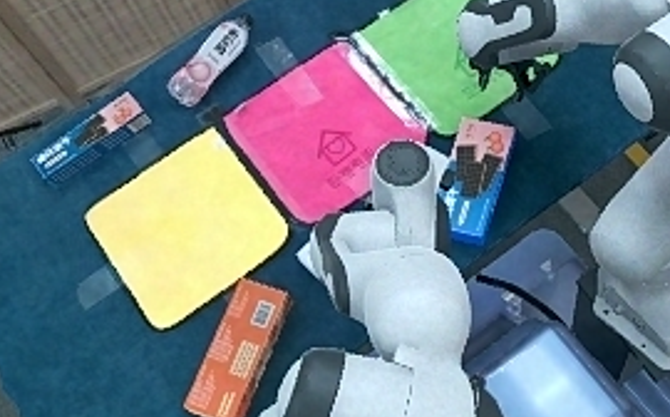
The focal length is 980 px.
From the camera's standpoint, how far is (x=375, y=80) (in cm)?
182.5

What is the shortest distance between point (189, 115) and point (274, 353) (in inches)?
19.75

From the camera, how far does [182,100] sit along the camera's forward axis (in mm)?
1845

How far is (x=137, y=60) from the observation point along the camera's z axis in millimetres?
2649

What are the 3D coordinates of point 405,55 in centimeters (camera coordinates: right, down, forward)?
(13.4, -28.7, 183.5)

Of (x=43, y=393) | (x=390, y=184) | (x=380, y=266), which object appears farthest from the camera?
(x=43, y=393)

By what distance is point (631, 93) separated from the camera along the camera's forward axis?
968mm

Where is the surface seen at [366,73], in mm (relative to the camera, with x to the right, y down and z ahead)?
(59, -253, 1835)

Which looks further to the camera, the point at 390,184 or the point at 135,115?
the point at 135,115

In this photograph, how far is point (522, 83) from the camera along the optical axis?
1.572 metres

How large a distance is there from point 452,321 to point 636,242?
396mm

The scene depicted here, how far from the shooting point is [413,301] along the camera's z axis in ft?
3.019

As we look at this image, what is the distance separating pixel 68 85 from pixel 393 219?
168.7 cm

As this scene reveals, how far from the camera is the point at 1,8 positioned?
7.763 feet

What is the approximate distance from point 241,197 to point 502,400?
593 mm

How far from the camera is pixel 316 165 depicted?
1.777 metres

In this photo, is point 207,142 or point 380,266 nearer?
point 380,266
